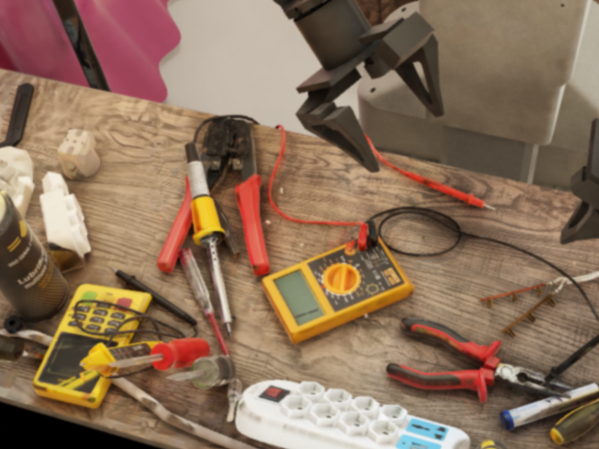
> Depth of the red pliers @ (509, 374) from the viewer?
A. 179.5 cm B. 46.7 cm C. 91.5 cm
C
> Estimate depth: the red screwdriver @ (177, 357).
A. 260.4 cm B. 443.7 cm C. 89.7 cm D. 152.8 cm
C
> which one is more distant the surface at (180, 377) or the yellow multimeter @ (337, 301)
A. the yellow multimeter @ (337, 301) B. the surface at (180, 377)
A
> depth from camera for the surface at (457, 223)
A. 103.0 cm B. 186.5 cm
A
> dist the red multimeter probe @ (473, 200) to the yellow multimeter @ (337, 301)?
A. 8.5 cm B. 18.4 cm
B
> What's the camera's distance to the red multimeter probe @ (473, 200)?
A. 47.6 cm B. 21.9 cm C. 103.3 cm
C
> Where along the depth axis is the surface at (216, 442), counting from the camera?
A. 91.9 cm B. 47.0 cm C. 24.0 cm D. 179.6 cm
A
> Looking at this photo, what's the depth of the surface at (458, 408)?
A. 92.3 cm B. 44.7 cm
A
